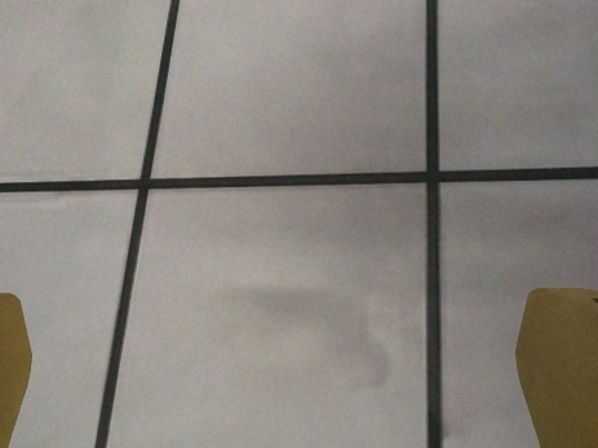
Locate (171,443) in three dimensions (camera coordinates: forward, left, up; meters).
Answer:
(0.191, 0.038, -0.066)

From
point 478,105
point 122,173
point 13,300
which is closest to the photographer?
point 13,300

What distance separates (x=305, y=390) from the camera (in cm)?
18.8

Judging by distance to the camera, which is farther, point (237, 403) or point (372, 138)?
point (372, 138)

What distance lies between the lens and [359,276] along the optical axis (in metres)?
0.20

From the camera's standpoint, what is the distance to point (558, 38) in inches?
8.26

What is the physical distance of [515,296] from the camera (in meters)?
0.18

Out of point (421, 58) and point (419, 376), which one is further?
point (421, 58)

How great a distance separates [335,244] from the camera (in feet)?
0.66

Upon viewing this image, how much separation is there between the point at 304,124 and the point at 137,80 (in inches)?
2.80

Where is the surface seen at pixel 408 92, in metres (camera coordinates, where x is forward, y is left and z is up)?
(0.215, -0.037, 0.044)

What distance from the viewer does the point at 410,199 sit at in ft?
0.66

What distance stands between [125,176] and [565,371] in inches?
7.07

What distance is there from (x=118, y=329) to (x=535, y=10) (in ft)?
0.57

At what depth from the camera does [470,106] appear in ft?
0.68

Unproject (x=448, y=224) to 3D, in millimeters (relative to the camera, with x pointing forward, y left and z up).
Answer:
(196, -46, 0)

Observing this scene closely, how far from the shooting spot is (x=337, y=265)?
0.654 ft

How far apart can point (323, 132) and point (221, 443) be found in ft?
0.34

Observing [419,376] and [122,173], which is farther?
[122,173]

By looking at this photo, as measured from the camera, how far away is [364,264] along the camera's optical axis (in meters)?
0.20

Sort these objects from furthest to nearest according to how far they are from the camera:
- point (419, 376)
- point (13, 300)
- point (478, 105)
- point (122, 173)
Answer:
point (122, 173)
point (478, 105)
point (419, 376)
point (13, 300)

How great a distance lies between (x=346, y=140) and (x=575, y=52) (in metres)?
0.08
